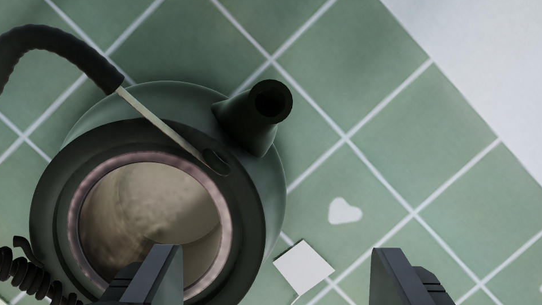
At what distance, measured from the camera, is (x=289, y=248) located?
0.27 meters

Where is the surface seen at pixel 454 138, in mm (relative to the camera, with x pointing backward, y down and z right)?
(-257, -6, 82)

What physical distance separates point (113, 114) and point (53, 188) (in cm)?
3.2

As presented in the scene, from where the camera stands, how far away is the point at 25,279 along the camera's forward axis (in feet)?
0.62

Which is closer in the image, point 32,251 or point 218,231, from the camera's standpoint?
point 32,251

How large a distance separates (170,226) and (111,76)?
98mm

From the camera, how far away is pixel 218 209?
19.8 cm

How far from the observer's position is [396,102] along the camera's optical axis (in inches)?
9.94

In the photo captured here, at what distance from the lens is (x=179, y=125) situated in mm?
188

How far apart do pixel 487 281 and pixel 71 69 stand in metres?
0.21

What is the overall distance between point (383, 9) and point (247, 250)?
0.12 meters

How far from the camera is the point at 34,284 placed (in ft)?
0.62

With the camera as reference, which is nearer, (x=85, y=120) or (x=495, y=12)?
(x=85, y=120)

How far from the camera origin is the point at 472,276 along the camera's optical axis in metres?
0.27

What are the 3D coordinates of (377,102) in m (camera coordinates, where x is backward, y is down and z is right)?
(-0.252, -0.022, 0.047)

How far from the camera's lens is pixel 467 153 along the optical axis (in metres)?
0.26

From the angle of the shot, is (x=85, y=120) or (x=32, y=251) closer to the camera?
(x=32, y=251)

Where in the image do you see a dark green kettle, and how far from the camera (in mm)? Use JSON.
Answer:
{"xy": [204, 151], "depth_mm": 188}
